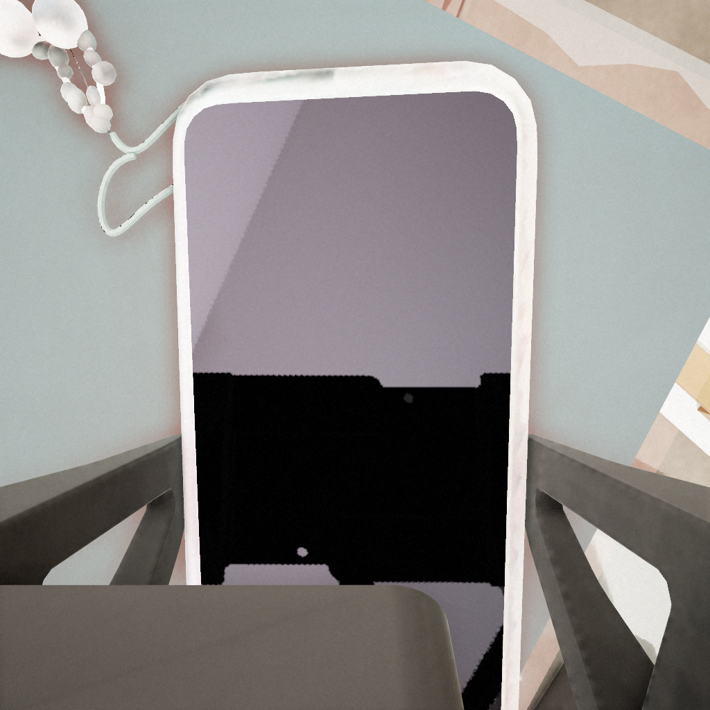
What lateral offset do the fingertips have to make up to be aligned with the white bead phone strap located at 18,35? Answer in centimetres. 7.1 cm to the left
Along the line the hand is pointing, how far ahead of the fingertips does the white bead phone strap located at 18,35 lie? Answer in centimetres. Approx. 2.1 cm
